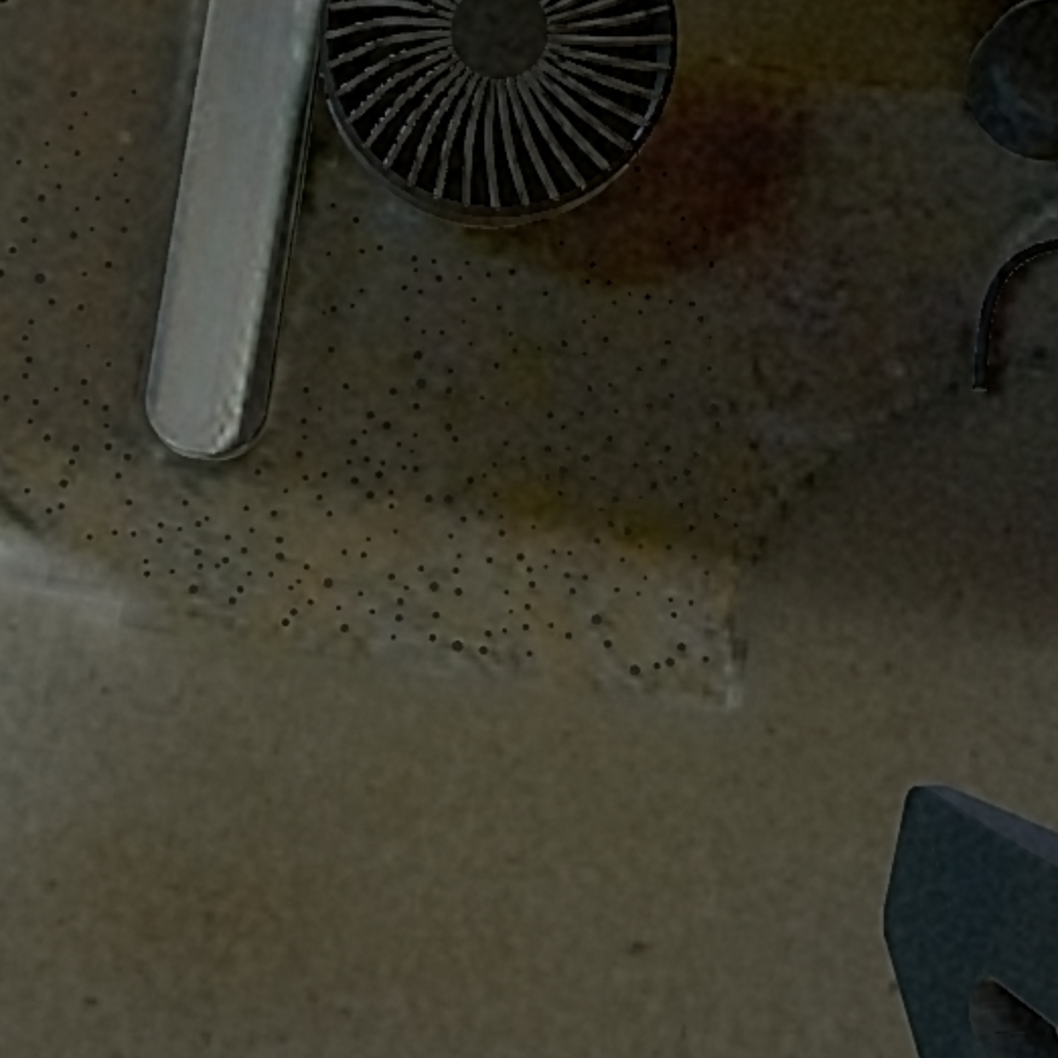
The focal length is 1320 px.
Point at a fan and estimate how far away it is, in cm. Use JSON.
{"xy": [452, 71], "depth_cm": 74.8}
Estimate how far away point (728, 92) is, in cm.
83.9
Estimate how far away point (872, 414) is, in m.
0.804
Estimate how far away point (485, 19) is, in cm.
74.9
